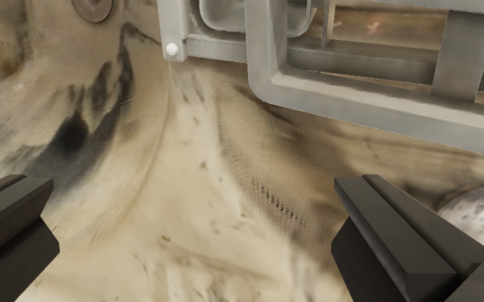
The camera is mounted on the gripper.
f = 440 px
How much should the end effector move right or left, up or down, and forward or back to get to the round disc at (99, 13) (cm)? Roughly is fine. Just the number. Use signs: + is right and up and forward.

(-14, 9, 37)

does the gripper need to shift left to line up with point (274, 16)
True or false?

false

As seen by the hand camera, should the hand move up or down to line up on point (274, 16)?

up

In which direction and by how much should the end effector translate sideways to align with point (369, 157) (cm)? Roughly is fine. Just the number. Positive means right.

10

How far to the left or right of where the gripper is pointing is point (94, 196) (cm)? Roughly is fine. Just the number. Use signs: + is right.

-13

Ignoring left-right and up-down, how far ahead of the fingers along the tool axis is point (369, 157) (cm)? Roughly is fine. Just the number.

17

Tell me how much farther the gripper must advance to line up with point (94, 196). (Unit: cm) Roughly is fine. Just the number.

28

Is the gripper going to be short of point (274, 16) even after moving 4 cm in the direction it points? True or false?

true

